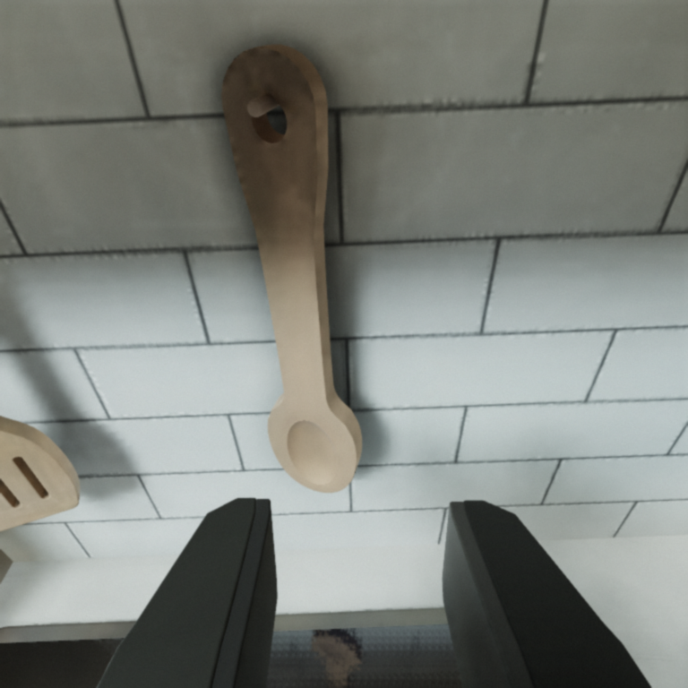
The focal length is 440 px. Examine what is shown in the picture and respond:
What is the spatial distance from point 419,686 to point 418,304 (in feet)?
0.56

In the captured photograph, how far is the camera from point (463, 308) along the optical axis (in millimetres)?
153

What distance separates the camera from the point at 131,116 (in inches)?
4.51

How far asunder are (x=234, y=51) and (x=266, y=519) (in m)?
0.11

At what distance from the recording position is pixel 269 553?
0.257 feet

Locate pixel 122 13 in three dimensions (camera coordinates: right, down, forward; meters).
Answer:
(-0.051, -0.076, 0.102)

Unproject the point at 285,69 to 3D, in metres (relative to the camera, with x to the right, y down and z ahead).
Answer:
(-0.012, -0.056, 0.089)

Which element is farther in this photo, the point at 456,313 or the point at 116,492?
the point at 116,492

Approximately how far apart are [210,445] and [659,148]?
0.626 feet

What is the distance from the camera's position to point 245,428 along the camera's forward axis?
188 mm

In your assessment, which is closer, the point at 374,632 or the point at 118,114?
the point at 118,114

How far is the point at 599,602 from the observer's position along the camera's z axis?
22.3cm

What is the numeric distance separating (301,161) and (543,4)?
6.7 cm

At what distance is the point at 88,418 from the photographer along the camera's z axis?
0.598ft

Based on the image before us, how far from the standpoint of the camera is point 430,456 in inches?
7.94

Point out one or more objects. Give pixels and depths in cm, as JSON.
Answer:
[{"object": "wooden spoon", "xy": [281, 168], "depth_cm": 10.2}]

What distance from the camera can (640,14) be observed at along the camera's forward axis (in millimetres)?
104

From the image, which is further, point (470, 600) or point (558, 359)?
point (558, 359)
